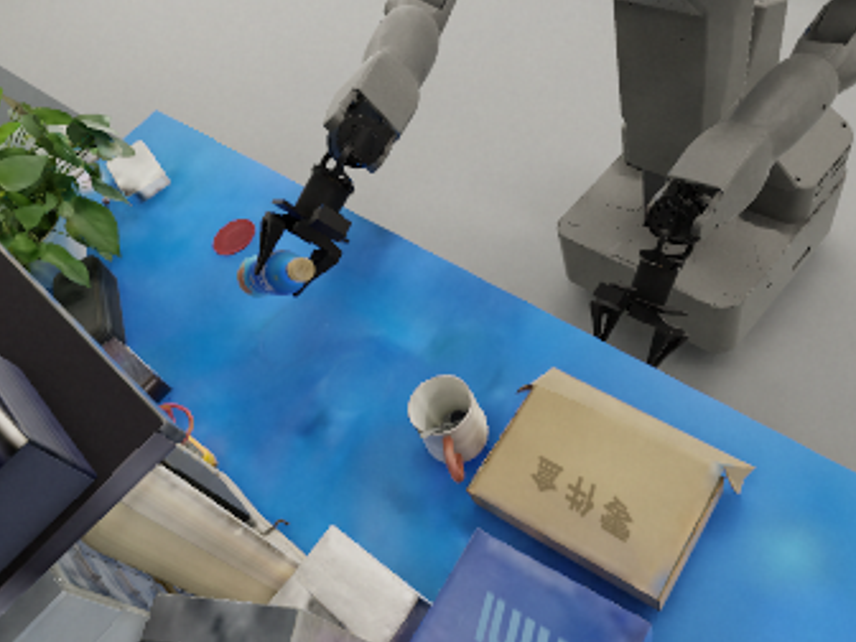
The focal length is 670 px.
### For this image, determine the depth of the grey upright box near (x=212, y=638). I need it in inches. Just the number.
21.5

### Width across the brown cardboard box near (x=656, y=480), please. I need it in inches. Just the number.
9.4

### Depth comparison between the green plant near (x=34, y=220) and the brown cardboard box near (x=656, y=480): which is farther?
green plant

